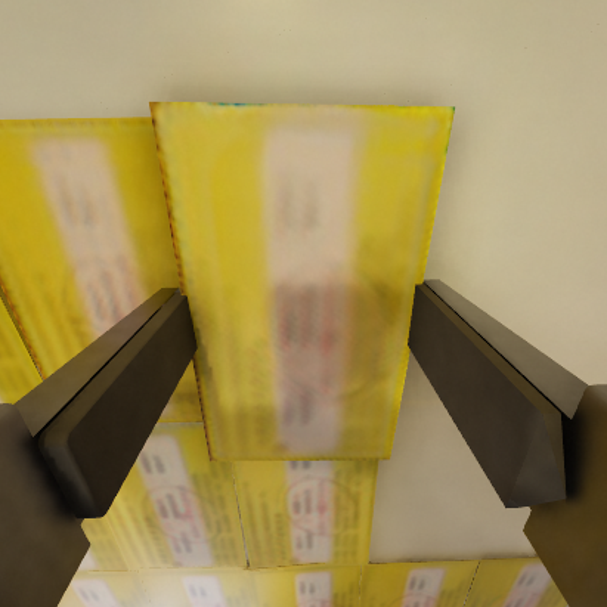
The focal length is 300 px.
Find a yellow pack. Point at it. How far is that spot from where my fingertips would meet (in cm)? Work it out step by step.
Where the fingertips would meet: pixel (301, 314), depth ≈ 7.4 cm
Yellow pack: pixel (257, 228), depth ≈ 6.2 cm
Ahead = object depth - fingertip depth = 6.2 - 7.4 = -1.2 cm
Right of the fingertips ≈ -0.9 cm
Down from the fingertips ≈ -1.8 cm
Distance = √(ahead² + right² + down²) = √((-1.2)² + (-0.9)² + (-1.8)²) = 2.3 cm
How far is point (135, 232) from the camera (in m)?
0.078
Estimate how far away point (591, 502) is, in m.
0.030
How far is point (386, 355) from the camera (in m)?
0.076
